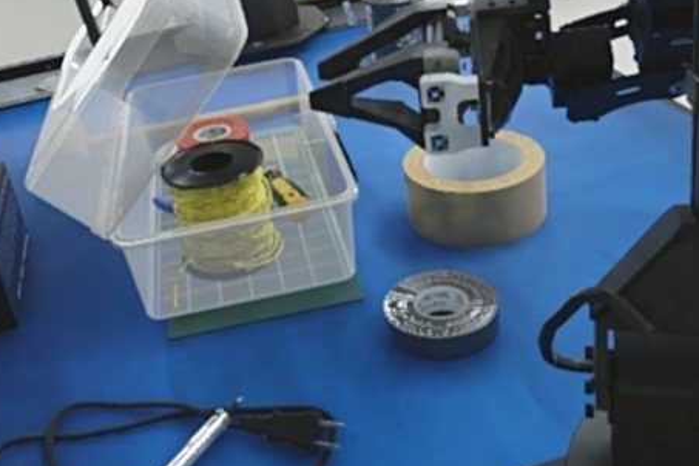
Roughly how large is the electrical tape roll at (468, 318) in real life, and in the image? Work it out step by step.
Physical size ≈ 7.5 cm
Opposite edges: (384, 315), (499, 315)
Size in pixels = 499 - 384 = 115 px
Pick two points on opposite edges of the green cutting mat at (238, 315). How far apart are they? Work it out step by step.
Physical size ≈ 14.4 cm
Opposite edges: (168, 334), (359, 284)
Size in pixels = √((359 - 168)² + (334 - 284)²) = 197 px
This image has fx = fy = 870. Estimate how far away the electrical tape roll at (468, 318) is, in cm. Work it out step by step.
Distance from the camera = focal length × physical size / size in pixels = 870 × 7.5 / 115 = 56.7 cm
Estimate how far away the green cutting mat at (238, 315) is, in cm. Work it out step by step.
Distance from the camera = focal length × physical size / size in pixels = 870 × 14.4 / 197 = 63.6 cm
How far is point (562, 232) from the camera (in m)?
0.67
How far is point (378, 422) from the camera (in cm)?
51.6
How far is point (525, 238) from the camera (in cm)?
66.8
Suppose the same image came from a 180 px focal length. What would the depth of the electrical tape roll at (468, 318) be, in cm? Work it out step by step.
Distance from the camera = focal length × physical size / size in pixels = 180 × 7.5 / 115 = 11.7 cm
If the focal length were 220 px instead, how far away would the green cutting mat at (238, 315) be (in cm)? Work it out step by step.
Distance from the camera = focal length × physical size / size in pixels = 220 × 14.4 / 197 = 16.1 cm
